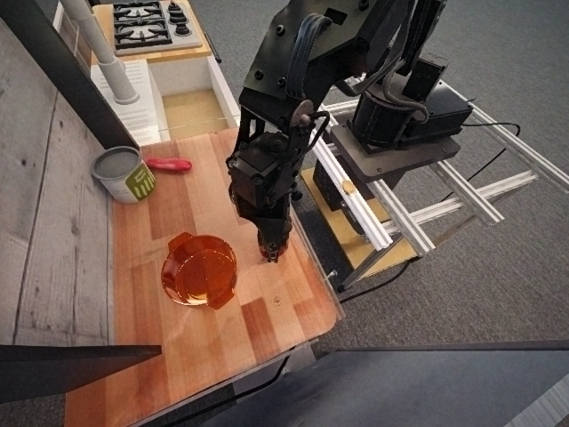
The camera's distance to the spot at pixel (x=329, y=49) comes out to 11 cm.
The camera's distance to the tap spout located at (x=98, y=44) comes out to 39 cm.
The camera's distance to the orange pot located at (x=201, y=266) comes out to 30 cm.
